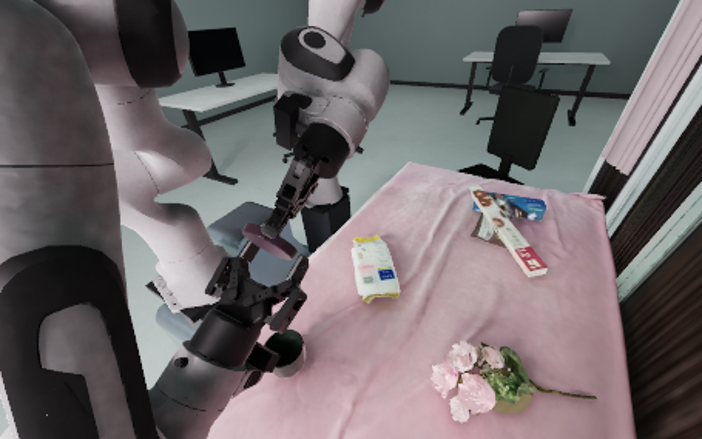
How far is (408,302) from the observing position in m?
0.662

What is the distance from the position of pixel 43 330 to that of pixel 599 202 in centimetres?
130.6

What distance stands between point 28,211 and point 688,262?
0.919 m

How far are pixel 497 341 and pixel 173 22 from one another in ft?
2.345

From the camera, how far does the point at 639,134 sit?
1118 millimetres

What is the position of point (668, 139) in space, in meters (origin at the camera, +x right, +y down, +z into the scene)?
(1.250, -0.314, 1.022)

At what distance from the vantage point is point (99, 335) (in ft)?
0.612

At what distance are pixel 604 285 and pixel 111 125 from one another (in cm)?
103.4

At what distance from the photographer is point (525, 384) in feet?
1.528

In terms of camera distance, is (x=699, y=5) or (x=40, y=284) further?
(x=699, y=5)

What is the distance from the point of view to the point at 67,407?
0.174m

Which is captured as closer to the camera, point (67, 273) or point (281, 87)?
point (67, 273)

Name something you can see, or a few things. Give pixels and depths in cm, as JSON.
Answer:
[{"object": "blue box", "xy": [517, 207], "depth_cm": 87.5}, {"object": "pink artificial flower bouquet", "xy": [514, 388], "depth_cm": 46.1}]

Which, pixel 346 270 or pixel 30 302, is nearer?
pixel 30 302

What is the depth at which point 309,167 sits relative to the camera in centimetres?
34.2

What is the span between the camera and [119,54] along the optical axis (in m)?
0.252

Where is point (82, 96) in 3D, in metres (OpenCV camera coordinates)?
(-0.185, -0.086, 0.203)

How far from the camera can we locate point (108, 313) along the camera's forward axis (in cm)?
19.0
